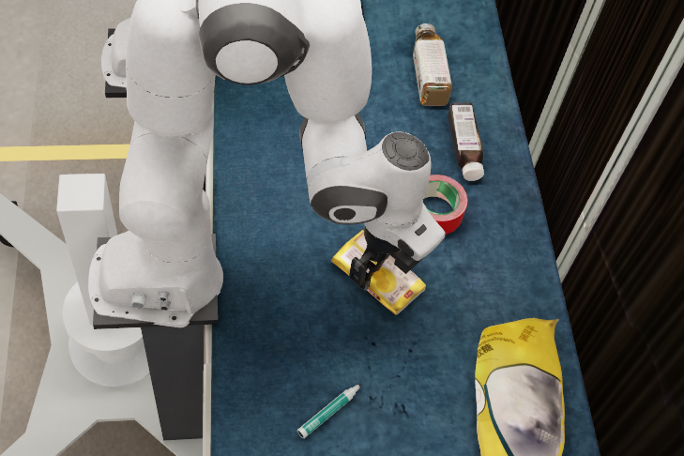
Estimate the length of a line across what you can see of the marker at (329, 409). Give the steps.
Actual size ≈ 13.2 cm
Endpoints: (299, 435), (361, 383)
Apparent size = √((361 - 299)² + (435 - 383)²) = 81 px
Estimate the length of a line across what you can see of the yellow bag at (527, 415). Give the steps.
Actual size ≈ 14.2 cm
Endpoints: (476, 418), (564, 413)
Apparent size = √((564 - 476)² + (418 - 413)²) = 88 px
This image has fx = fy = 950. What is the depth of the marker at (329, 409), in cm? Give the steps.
Distance from the camera = focal length · actual size / apparent size = 950 · 13.2 / 81 = 154.8 cm
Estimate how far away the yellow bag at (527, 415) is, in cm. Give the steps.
Distance from the camera = focal length · actual size / apparent size = 950 · 14.2 / 88 = 153.3 cm
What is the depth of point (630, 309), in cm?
170.8
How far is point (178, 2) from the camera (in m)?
1.08
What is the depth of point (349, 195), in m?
1.35
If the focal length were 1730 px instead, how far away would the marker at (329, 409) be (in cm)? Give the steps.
Distance from the camera = focal length · actual size / apparent size = 1730 · 13.2 / 81 = 281.9 cm
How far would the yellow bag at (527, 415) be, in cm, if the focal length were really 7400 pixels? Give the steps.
Distance from the camera = focal length · actual size / apparent size = 7400 · 14.2 / 88 = 1194.1 cm
